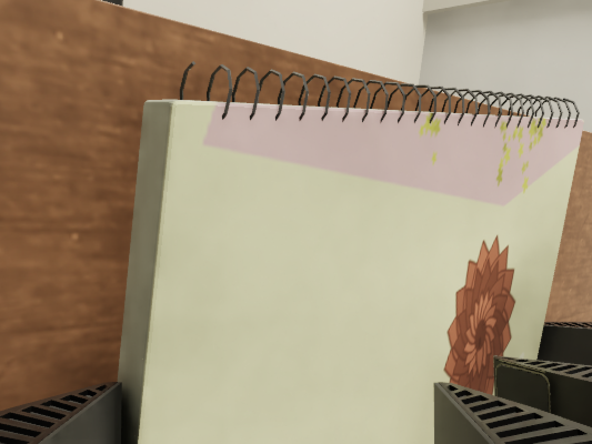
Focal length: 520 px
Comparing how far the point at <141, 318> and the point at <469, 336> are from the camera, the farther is the point at <469, 336>.
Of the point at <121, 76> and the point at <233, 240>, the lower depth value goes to the point at <233, 240>.
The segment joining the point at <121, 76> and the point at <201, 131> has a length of 57 mm.
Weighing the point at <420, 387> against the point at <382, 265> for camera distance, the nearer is the point at <382, 265>.
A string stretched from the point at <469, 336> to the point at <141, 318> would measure 137 mm.
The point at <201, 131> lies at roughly 121 mm from the camera.
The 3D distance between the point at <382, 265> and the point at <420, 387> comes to 57 mm.
